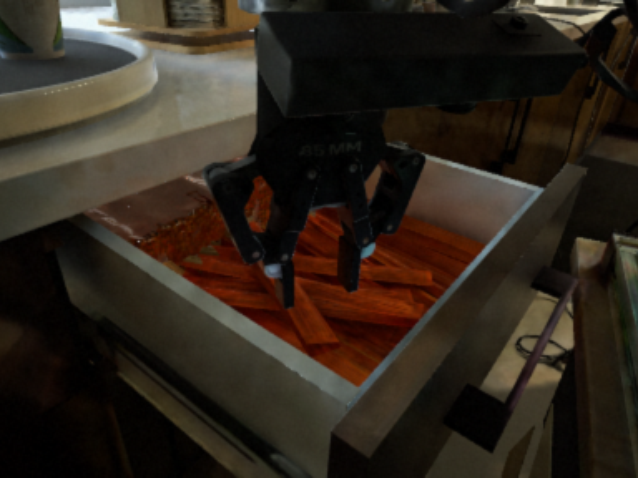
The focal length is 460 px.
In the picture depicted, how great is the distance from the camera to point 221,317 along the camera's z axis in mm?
282

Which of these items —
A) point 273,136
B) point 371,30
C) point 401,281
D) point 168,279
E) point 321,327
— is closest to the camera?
point 371,30

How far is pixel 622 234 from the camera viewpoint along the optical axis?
454 mm

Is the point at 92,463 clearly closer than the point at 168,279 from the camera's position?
No

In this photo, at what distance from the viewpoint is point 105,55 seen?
0.52m

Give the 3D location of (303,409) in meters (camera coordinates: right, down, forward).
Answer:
(-0.009, 0.096, 0.259)

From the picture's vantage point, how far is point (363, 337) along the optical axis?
37.2cm

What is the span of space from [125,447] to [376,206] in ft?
1.15

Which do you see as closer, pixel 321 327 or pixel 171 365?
pixel 321 327

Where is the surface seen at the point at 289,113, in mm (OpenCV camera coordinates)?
(-10, -42, 153)

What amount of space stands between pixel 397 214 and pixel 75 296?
12.14 inches

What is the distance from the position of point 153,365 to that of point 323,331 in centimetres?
13.8

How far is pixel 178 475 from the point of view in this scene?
1.578 feet

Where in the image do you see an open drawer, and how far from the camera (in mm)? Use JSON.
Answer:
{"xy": [238, 370], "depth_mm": 291}

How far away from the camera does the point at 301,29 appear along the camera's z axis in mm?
154

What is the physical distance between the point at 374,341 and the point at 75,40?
0.54 m

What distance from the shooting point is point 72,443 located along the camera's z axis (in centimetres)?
40.0

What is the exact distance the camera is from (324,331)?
331 mm
